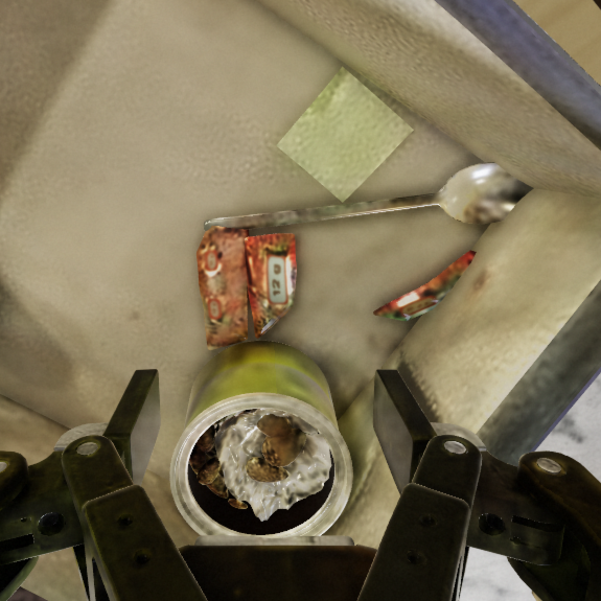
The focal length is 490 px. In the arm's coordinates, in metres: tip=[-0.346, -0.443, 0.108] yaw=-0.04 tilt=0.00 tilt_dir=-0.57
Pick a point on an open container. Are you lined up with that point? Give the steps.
Open container: pixel (254, 433)
Going straight down, the gripper lands at: (259, 287)
Error right in the image ≈ -0.002 m
Error up in the image ≈ -0.071 m
Image right, in the arm's axes = (cos(yaw), sin(yaw)) = (cos(-0.04), sin(-0.04)) = (0.999, -0.040)
Image up, in the arm's axes = (-sin(yaw), cos(yaw)) = (0.040, 0.999)
Move = error right × image right + error up × image up = -0.002 × (0.999, -0.040) + (-0.071) × (0.040, 0.999) = (-0.005, -0.071) m
Target = tip + move = (-0.346, -0.443) + (-0.005, -0.071) = (-0.351, -0.514) m
Length of the move = √((-0.005)² + (-0.071)²) = 0.071 m
Lined up (within 0.02 m)? 0.071 ≥ 0.02, so no
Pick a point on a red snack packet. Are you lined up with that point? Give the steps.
Red snack packet: pixel (222, 321)
Going straight down, the gripper lands at: (259, 287)
Error right in the image ≈ -0.020 m
Error up in the image ≈ -0.021 m
Image right, in the arm's axes = (cos(yaw), sin(yaw)) = (cos(-0.04), sin(-0.04)) = (0.999, -0.040)
Image up, in the arm's axes = (-sin(yaw), cos(yaw)) = (0.040, 0.999)
Move = error right × image right + error up × image up = -0.020 × (0.999, -0.040) + (-0.021) × (0.040, 0.999) = (-0.021, -0.020) m
Target = tip + move = (-0.346, -0.443) + (-0.021, -0.020) = (-0.367, -0.463) m
Length of the move = √((-0.021)² + (-0.020)²) = 0.029 m
Lined up (within 0.02 m)? 0.029 ≥ 0.02, so no
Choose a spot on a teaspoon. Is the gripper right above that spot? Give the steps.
Teaspoon: pixel (472, 186)
Going straight down, the gripper lands at: (259, 287)
Error right in the image ≈ 0.113 m
Error up in the image ≈ 0.055 m
Image right, in the arm's axes = (cos(yaw), sin(yaw)) = (cos(-0.04), sin(-0.04)) = (0.999, -0.040)
Image up, in the arm's axes = (-sin(yaw), cos(yaw)) = (0.040, 0.999)
Move = error right × image right + error up × image up = 0.113 × (0.999, -0.040) + 0.055 × (0.040, 0.999) = (0.115, 0.050) m
Target = tip + move = (-0.346, -0.443) + (0.115, 0.050) = (-0.231, -0.393) m
Length of the move = √(0.115² + 0.050²) = 0.125 m
Lined up (within 0.02 m)? 0.125 ≥ 0.02, so no
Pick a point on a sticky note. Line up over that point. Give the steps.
Sticky note: pixel (334, 125)
Going straight down, the gripper lands at: (259, 287)
Error right in the image ≈ 0.039 m
Error up in the image ≈ 0.086 m
Image right, in the arm's axes = (cos(yaw), sin(yaw)) = (cos(-0.04), sin(-0.04)) = (0.999, -0.040)
Image up, in the arm's axes = (-sin(yaw), cos(yaw)) = (0.040, 0.999)
Move = error right × image right + error up × image up = 0.039 × (0.999, -0.040) + 0.086 × (0.040, 0.999) = (0.042, 0.084) m
Target = tip + move = (-0.346, -0.443) + (0.042, 0.084) = (-0.304, -0.359) m
Length of the move = √(0.042² + 0.084²) = 0.094 m
Lined up before moving (within 0.02 m)? 0.094 ≥ 0.02, so no
